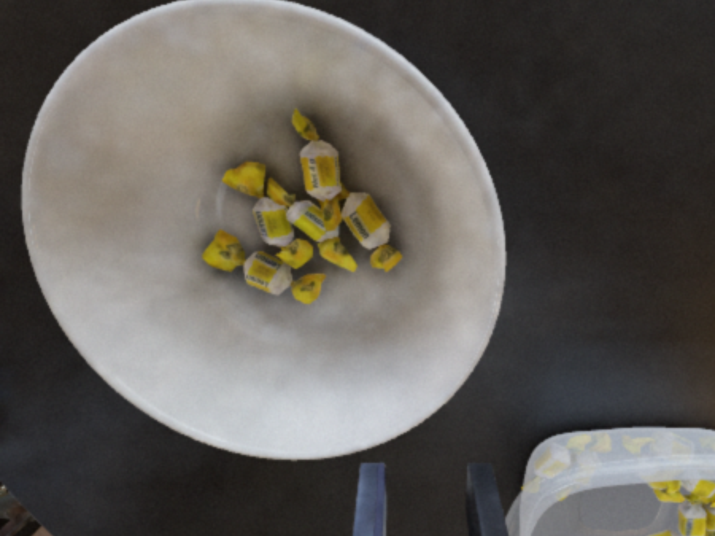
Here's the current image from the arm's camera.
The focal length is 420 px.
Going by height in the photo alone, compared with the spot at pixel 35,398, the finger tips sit lower.
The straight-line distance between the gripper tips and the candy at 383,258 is 4.1 inches.
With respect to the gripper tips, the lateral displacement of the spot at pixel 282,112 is 2.4 inches to the left.
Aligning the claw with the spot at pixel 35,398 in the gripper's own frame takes 9.5 inches to the left and 2.3 inches down.
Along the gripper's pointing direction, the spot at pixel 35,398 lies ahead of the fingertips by 4.8 inches.
